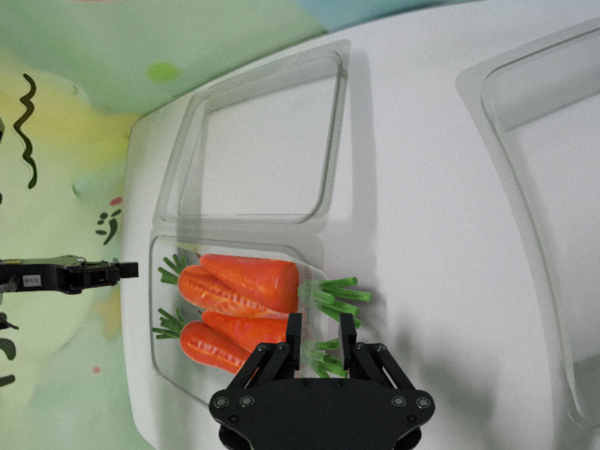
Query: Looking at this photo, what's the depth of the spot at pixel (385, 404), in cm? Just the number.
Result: 10.5
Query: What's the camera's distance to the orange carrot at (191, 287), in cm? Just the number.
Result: 29.2
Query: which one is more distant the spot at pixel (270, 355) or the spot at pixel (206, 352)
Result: spot at pixel (206, 352)
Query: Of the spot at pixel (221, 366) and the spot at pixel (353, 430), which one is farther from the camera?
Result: spot at pixel (221, 366)
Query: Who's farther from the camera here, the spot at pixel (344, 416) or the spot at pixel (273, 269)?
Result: spot at pixel (273, 269)
